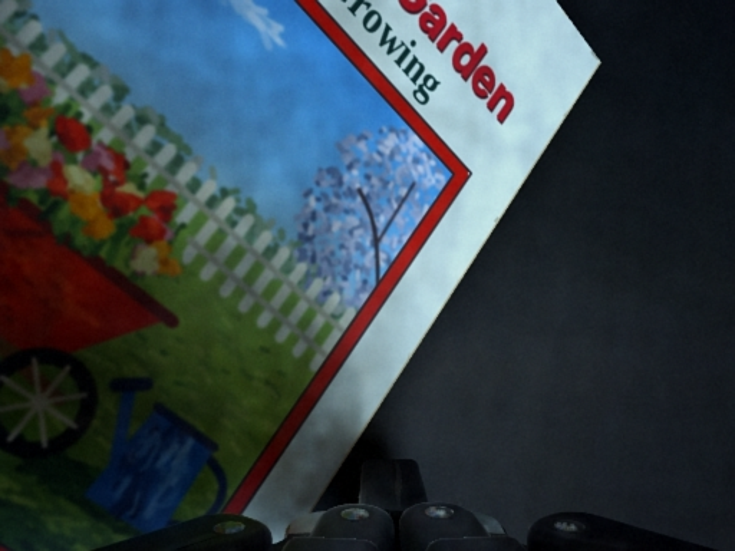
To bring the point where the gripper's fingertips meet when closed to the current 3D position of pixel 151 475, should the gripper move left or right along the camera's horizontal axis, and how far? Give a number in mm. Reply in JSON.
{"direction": "left", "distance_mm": 41}

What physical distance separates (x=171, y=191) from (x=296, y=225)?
0.079 feet

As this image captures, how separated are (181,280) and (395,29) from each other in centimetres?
6.6

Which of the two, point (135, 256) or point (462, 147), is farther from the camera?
point (462, 147)

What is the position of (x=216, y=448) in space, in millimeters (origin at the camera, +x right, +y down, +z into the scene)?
(-27, 30, 135)

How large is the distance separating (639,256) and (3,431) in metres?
0.159

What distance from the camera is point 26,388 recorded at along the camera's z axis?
0.119 m

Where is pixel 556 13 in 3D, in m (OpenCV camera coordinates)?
(0.043, -0.060, 0.176)

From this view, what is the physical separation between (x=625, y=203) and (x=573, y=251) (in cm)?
2.3

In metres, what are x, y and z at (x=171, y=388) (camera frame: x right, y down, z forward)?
(-0.033, 0.019, 0.131)

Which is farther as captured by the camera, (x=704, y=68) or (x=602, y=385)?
(x=704, y=68)

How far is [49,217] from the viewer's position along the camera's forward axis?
12.1 cm

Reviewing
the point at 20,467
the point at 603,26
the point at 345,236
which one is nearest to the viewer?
the point at 20,467

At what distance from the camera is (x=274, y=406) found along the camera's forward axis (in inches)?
5.54

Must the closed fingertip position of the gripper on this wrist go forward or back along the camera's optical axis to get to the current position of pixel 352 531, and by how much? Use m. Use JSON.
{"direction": "back", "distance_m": 0.052}

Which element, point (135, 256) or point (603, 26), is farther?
point (603, 26)

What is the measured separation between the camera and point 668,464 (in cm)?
21.3

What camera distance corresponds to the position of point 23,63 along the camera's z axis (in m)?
0.119

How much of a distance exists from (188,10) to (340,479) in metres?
0.096

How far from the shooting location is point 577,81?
7.08 inches

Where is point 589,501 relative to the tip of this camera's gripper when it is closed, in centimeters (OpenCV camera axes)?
(5.3, 0.9, 3.6)

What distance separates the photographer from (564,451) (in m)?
0.193

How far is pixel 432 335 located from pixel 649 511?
0.089 meters

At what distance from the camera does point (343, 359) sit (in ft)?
0.486

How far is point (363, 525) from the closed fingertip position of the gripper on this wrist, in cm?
5.1

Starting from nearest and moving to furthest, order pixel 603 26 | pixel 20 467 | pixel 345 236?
pixel 20 467, pixel 345 236, pixel 603 26

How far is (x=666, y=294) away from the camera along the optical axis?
0.696 feet
